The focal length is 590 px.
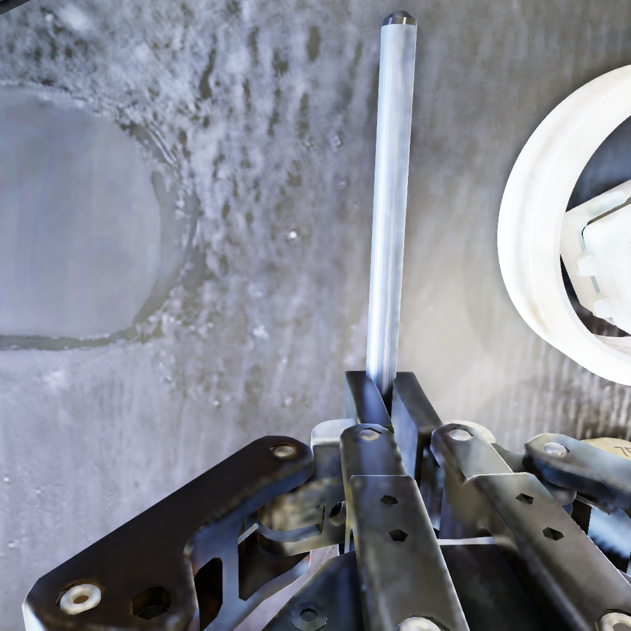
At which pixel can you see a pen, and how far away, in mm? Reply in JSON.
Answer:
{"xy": [382, 370], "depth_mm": 160}

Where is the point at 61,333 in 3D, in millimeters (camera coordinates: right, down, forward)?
(-78, 6, 181)

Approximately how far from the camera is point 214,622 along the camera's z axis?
0.333 ft

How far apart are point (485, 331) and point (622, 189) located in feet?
0.192

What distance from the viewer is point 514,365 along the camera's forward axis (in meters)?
0.198

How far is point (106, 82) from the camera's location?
162mm

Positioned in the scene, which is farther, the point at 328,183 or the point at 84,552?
the point at 328,183

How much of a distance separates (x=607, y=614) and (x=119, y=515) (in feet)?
0.544

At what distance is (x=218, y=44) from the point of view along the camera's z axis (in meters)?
0.162

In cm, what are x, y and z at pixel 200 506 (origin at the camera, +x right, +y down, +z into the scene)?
(-1.9, 3.2, 10.0)

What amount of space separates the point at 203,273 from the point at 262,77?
5.9 centimetres

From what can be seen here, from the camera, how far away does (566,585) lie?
0.078 meters

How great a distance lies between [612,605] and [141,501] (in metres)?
0.160

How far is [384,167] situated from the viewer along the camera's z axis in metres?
0.146

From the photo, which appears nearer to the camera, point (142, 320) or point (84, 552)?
point (84, 552)

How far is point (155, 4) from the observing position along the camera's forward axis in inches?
6.22

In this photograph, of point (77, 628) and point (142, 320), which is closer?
point (77, 628)

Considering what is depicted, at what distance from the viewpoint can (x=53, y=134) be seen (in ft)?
0.540
